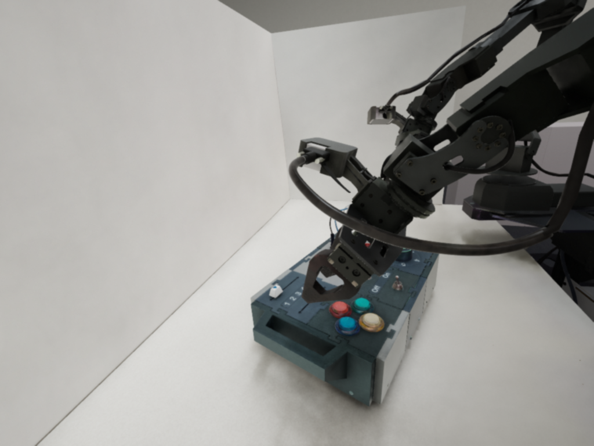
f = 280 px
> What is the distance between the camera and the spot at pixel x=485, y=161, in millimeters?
205mm
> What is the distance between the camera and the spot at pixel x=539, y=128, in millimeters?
193mm
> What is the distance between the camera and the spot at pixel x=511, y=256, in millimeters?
688mm
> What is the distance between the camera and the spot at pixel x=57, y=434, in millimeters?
352mm
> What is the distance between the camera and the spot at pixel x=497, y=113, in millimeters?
195mm
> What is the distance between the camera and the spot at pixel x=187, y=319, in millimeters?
537mm
